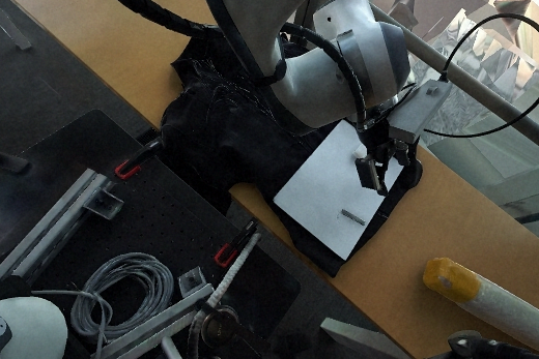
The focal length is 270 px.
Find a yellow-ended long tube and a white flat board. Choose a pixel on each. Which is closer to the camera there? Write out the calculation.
Yellow-ended long tube: pixel (478, 301), depth ~ 52.2 cm
White flat board: pixel (336, 169), depth ~ 63.8 cm
Depths: 52.2 < 63.8
Closer: yellow-ended long tube
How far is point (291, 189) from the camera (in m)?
0.592
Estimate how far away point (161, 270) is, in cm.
47.1
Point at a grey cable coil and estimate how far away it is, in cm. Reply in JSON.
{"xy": [85, 297], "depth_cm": 42.9}
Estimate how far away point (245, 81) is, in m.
0.674
